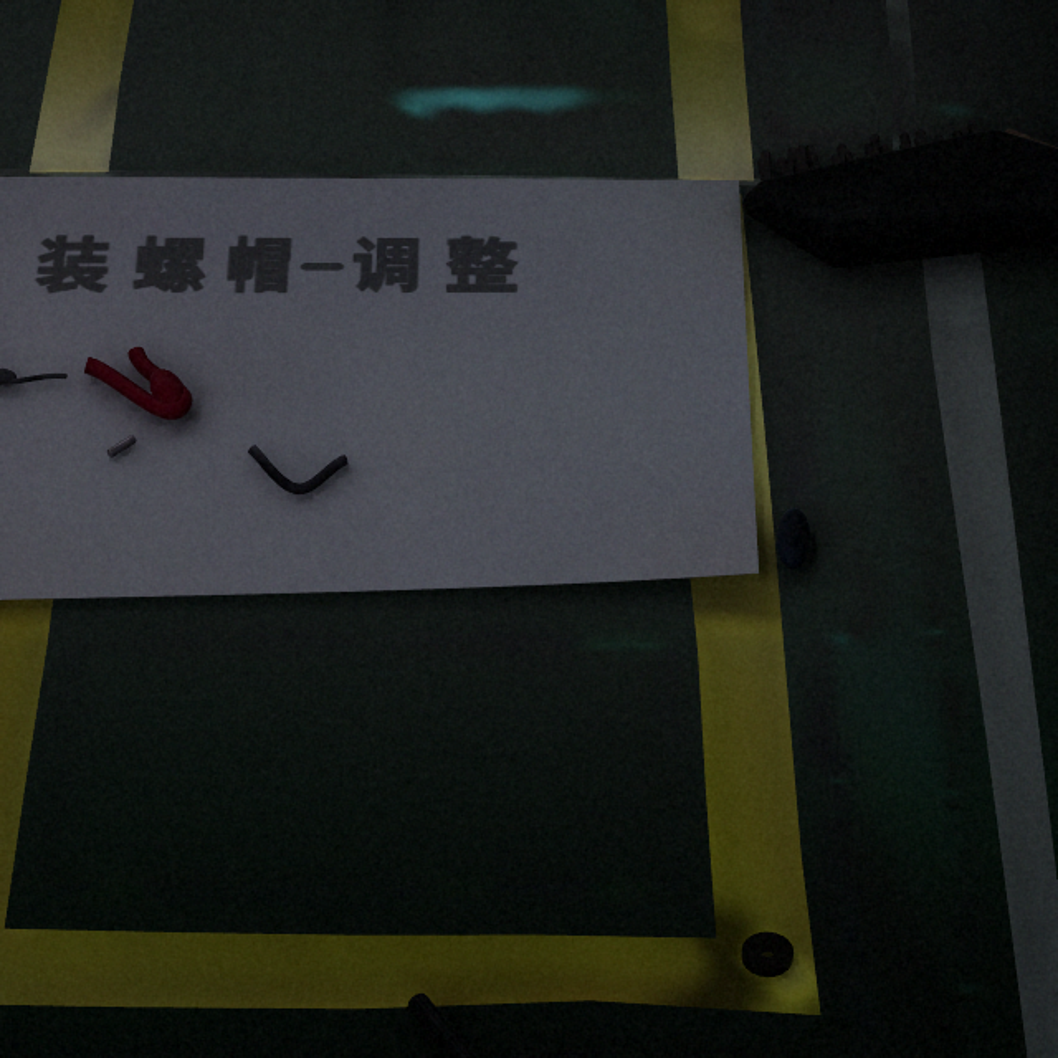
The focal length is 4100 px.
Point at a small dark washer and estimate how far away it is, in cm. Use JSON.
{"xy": [757, 939], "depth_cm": 85.1}
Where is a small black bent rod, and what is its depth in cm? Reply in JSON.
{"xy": [280, 481], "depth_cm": 95.3}
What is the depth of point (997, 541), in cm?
94.4
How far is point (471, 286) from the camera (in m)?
1.009
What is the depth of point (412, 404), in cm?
97.7
